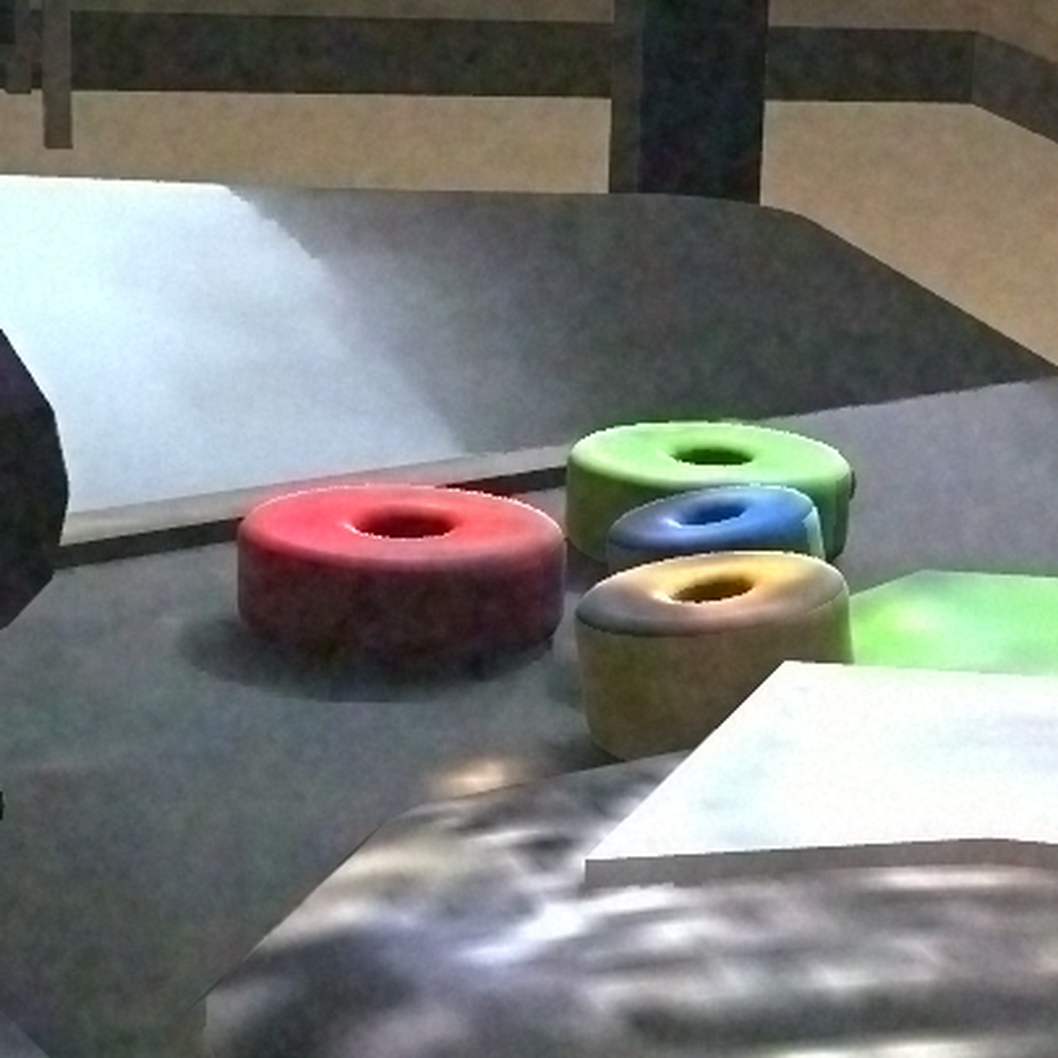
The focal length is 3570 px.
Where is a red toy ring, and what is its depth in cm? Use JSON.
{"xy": [299, 596], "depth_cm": 37.5}
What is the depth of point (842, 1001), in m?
0.258
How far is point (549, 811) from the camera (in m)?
0.301
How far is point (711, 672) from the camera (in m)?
0.344
